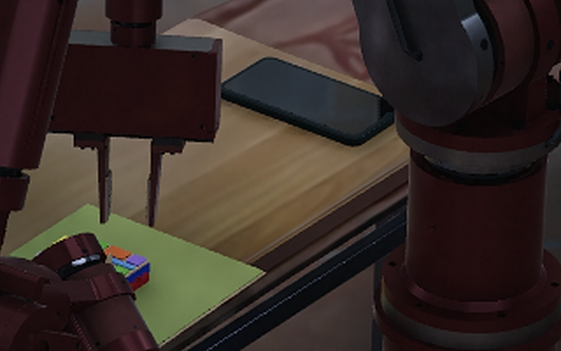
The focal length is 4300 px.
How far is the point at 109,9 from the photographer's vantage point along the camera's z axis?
11.322 feet

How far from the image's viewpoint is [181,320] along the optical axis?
3582mm

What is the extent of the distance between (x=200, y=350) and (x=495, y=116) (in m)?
0.593

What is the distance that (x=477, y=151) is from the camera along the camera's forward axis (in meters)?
3.056

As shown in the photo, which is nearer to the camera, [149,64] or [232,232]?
[149,64]

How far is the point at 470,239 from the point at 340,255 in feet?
2.090

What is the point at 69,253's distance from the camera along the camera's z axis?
301.3 cm

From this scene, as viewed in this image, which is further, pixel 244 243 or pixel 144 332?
pixel 244 243

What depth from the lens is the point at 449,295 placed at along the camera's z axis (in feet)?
10.275

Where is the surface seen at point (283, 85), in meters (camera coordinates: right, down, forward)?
(0.002, -0.083, 3.933)

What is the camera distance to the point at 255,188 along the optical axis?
3785 mm

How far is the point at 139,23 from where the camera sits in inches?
136.18

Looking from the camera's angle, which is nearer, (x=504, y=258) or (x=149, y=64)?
(x=504, y=258)

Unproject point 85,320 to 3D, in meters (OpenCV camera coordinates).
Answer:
(-0.136, 0.101, 2.997)

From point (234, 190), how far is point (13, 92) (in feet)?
3.577

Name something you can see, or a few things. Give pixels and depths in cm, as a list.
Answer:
- black smartphone (316, 106): 389.9 cm

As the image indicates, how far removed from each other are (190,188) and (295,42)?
0.326 m

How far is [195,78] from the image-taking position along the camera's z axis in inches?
136.02
